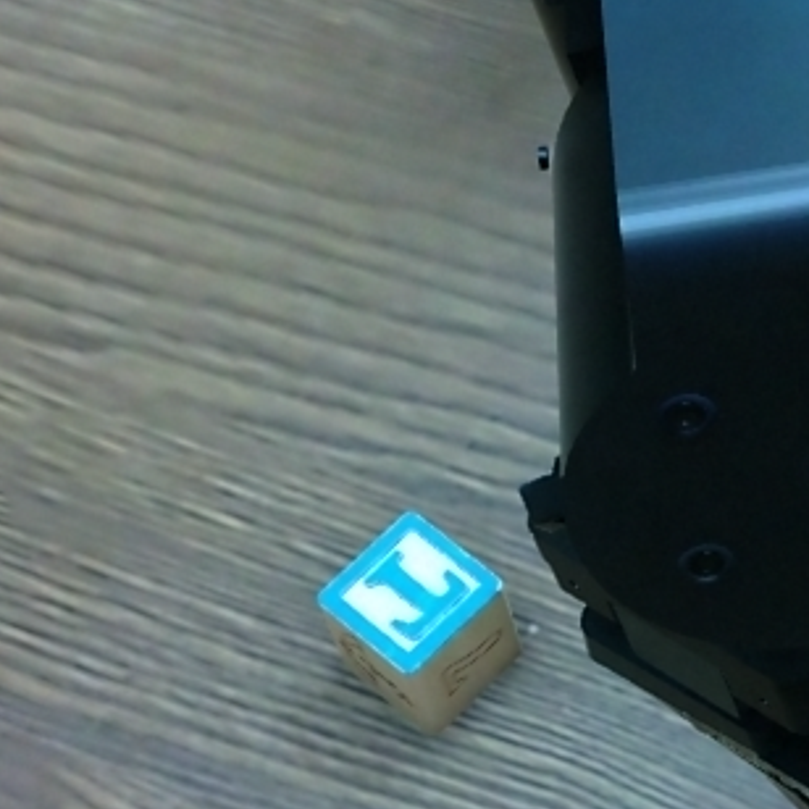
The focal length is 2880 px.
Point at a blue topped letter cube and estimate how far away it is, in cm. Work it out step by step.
Position in the image: (455, 639)
Endpoints: (357, 558), (487, 687)
Size in pixels = sqrt((487 - 357)^2 + (687 - 558)^2) = 183 px
Real size ≈ 4.2 cm
Depth = focal length * real size / size in pixels = 2880 * 4.2 / 183 = 66.1 cm
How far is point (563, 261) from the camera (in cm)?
35.3
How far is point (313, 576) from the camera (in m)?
0.666
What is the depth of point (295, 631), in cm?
65.9
